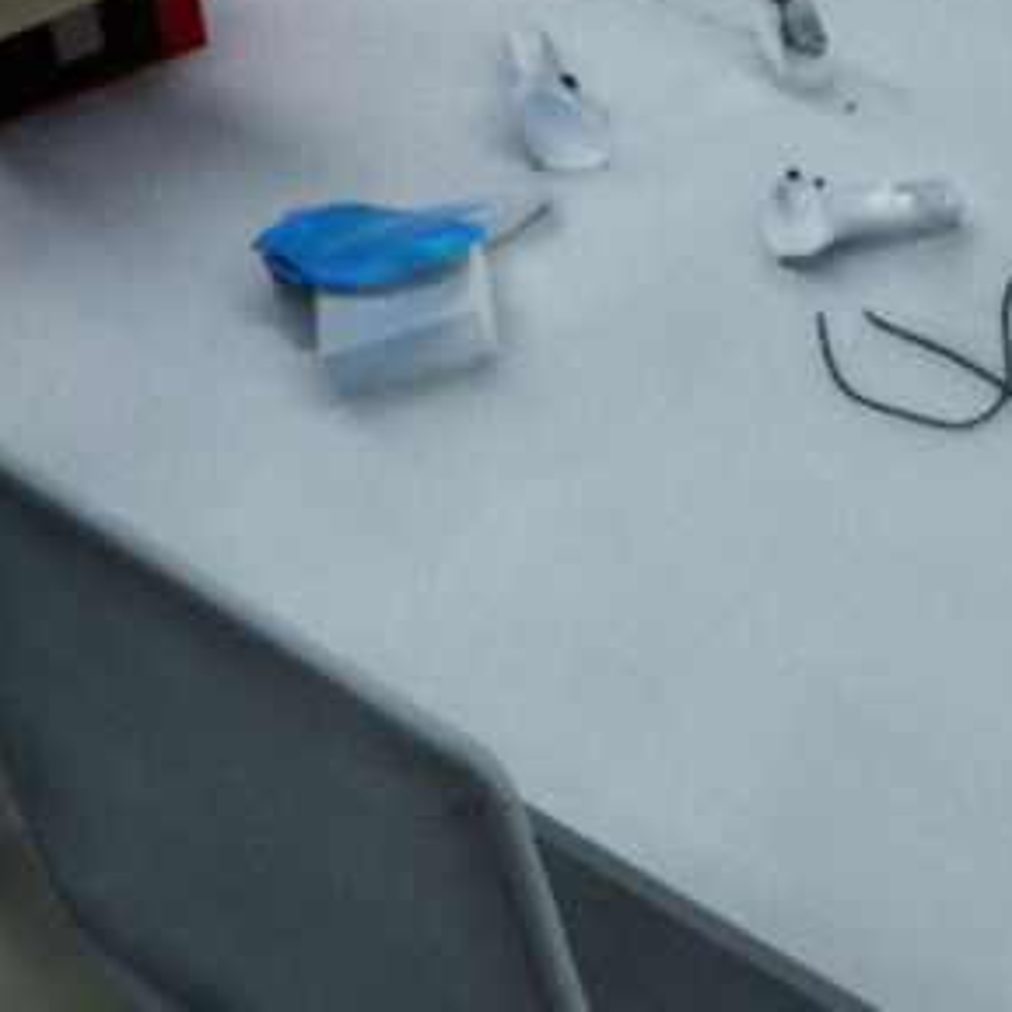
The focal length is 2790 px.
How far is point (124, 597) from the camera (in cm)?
133.7
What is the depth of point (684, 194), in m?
1.831
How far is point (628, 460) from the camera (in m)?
1.654
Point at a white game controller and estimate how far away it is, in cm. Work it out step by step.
Pixel: (814, 208)
Opposite edges: (763, 211), (962, 211)
Size in the image = 962 - 763 = 199 px
True size ≈ 12.7 cm
Depth = focal length * true size / size in the image = 2790 * 12.7 / 199 = 178.1 cm
